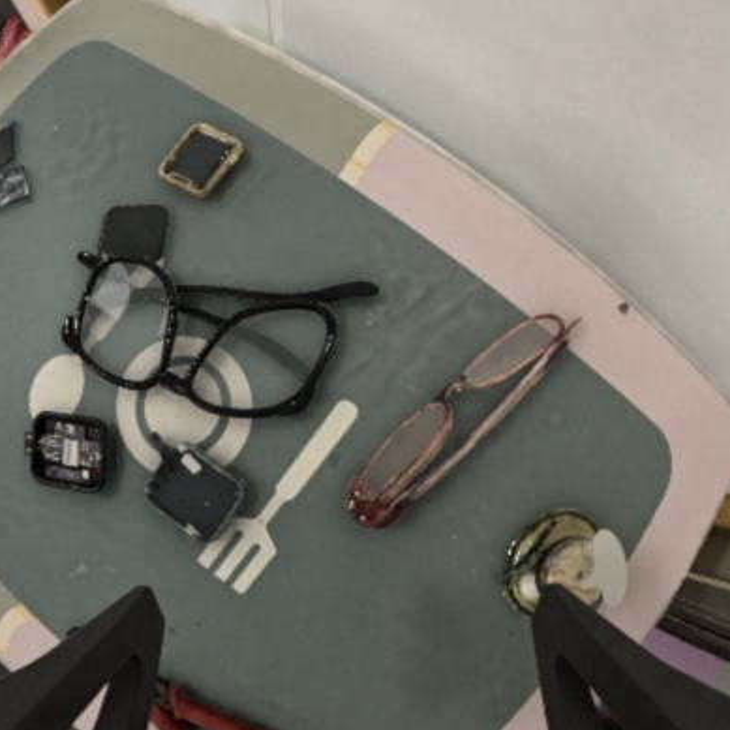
planar end effector move to the gold watch case @ <196, 166>:
Left by 3.4 inches, up by 3.5 inches.
planar end effector move to the red handled pliers @ <173, 729>:
Left by 3.7 inches, down by 6.8 inches.
the pink glasses @ <432, 425> lateral side relative to the gripper:
Right.
the black glasses @ <246, 357> left/right from fingers:
Left by 2.0 inches.
claw tip to the surface at <250, 509> distance:
5.7 inches.
